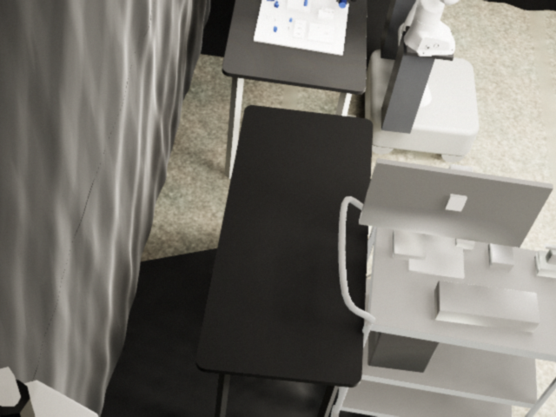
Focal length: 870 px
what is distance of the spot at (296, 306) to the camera 2.94 m
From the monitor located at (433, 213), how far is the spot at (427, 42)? 1.06 m
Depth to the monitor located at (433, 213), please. 2.92 m
